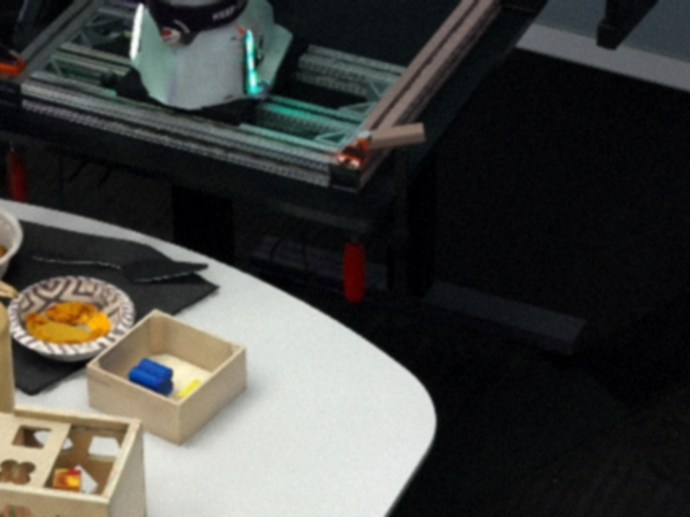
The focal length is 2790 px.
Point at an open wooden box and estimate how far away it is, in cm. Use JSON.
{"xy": [210, 349], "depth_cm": 323.1}
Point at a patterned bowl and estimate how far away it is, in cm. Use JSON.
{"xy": [100, 296], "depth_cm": 333.3}
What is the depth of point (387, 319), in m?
4.58
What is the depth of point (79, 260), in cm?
342.5
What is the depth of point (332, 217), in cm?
335.2
